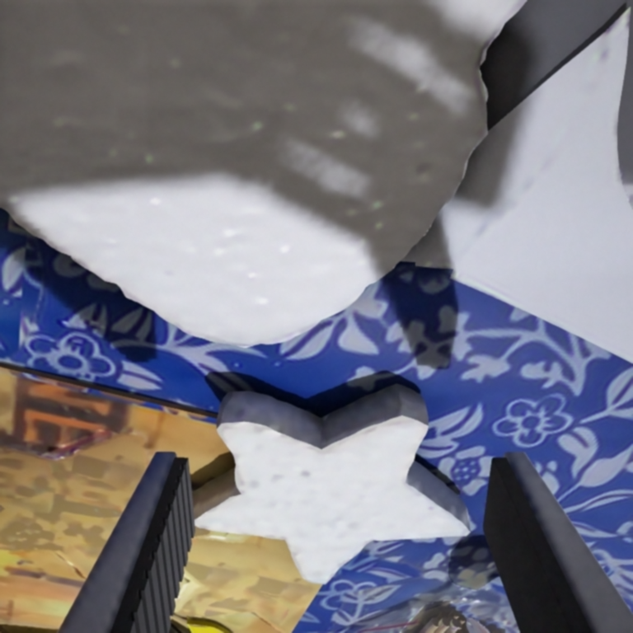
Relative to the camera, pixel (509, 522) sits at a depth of 0.119 meters.
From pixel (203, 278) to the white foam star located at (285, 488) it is 0.072 meters.
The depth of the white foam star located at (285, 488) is 0.170 meters.
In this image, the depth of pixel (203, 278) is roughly 0.128 meters.
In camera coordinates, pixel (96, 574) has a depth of 0.099 meters.
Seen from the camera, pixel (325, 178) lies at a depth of 0.116 meters.
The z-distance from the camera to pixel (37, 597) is 0.224 meters.
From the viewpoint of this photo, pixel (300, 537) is 0.183 meters away.
